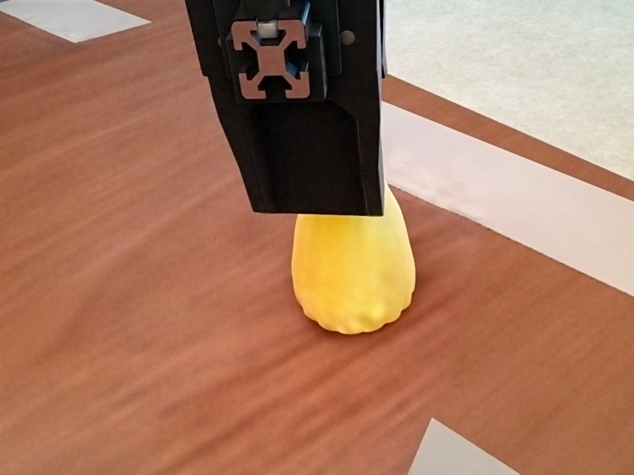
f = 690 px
What's the depth to point <3, 378>, in centimeters?
Answer:
~16 cm
At what distance from the camera does point <379, 411> appear, in centimeters?
Answer:
~15 cm
Of point <9, 42> and point <27, 409>, which sits deeper in the scene?
Answer:
point <9, 42>
